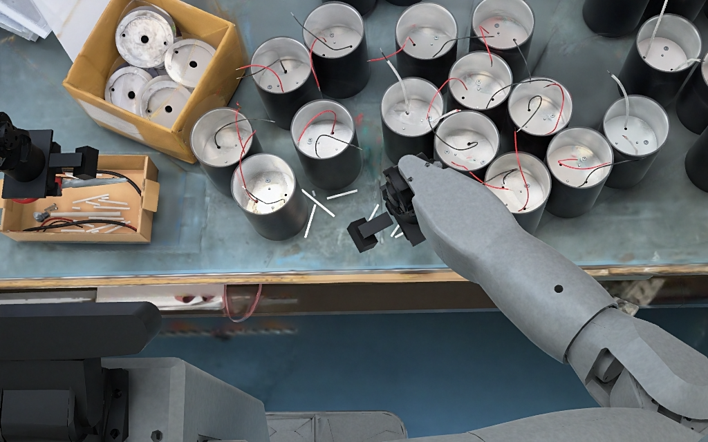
distance the black cylinder near (659,54) to the small brown cardboard tray near (10,210) (metres) = 1.05
range the point at (222,35) to the point at (508,202) (metres) = 0.52
more distant of the point at (659,382) / the small brown cardboard tray near (10,210) = small brown cardboard tray near (10,210)
the black cylinder near (659,54) z distance from camera (metres) = 1.52
the point at (508,202) camera distance (metres) = 1.47
